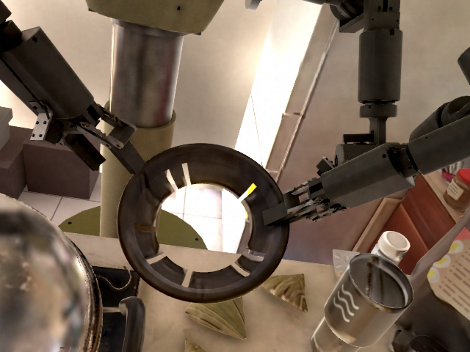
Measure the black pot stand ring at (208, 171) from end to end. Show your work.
Actual span ~ 25.7 cm
Opposite edges: (116, 223), (290, 223)
Apparent span = 290 - 116 = 174 px
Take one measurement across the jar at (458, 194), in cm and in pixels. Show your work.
Actual span ~ 7.5 cm
Opposite edges: (451, 206), (465, 185)
Apparent span = sqrt((465 - 451)**2 + (206 - 185)**2) = 25 px
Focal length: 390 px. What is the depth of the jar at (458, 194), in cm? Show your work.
Distance from the camera = focal length * actual span / apparent span = 390 * 7.5 / 25 = 117.0 cm
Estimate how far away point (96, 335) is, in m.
0.363
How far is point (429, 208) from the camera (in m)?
1.224
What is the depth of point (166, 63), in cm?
74.5
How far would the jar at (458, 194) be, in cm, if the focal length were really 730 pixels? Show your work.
Distance from the camera = focal length * actual span / apparent span = 730 * 7.5 / 25 = 219.0 cm
